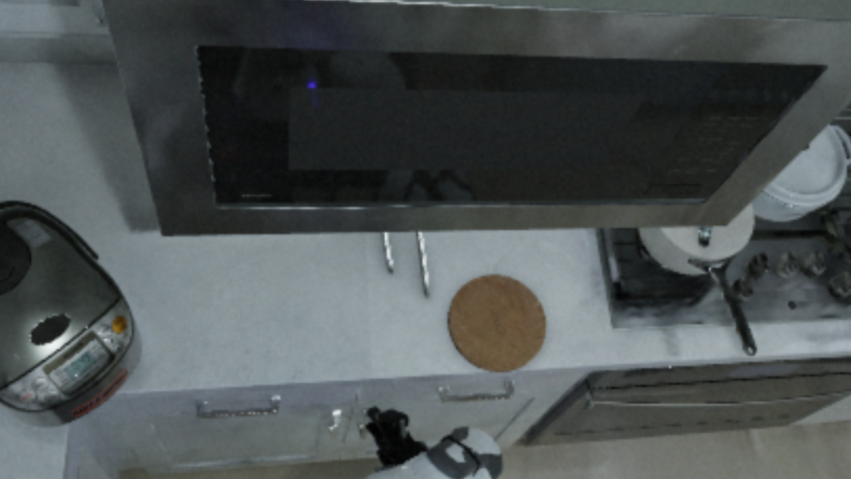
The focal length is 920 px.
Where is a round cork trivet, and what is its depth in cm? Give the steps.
Location: (494, 304)
Edge pixels: (447, 323), (545, 323)
Size in pixels = 545 - 447 = 98 px
True size ~ 18.2 cm
Depth = focal length * true size / size in pixels = 920 * 18.2 / 98 = 170.9 cm
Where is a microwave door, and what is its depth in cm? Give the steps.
Location: (316, 105)
Edge pixels: (207, 124), (683, 124)
Size in pixels = 683 - 207 = 476 px
True size ~ 50.5 cm
Depth = focal length * true size / size in pixels = 920 * 50.5 / 476 = 97.6 cm
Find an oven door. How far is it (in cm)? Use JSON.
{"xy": [808, 392], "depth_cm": 219.9}
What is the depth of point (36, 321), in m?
1.330
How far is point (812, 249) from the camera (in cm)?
193.7
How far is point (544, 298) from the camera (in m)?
1.753
